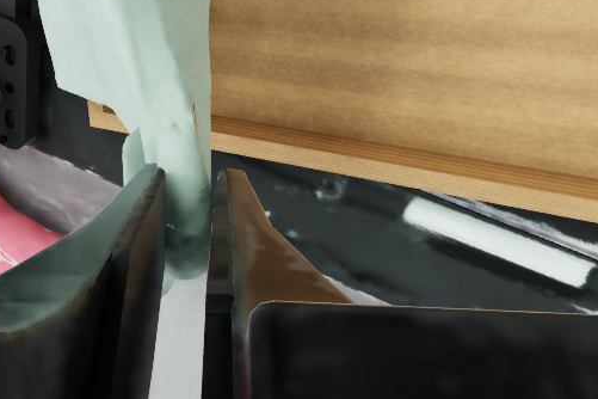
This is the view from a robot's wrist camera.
Would a 60mm advance of the TCP along its approach vector fall short of the wooden tray wall located at (x=402, y=160)? Yes or no?
Answer: Yes
hmm, the wooden tray wall located at (x=402, y=160)... left of my hand or right? Use a full sentence.
Answer: To bring the tool in line with the wooden tray wall located at (x=402, y=160), nudge it right.
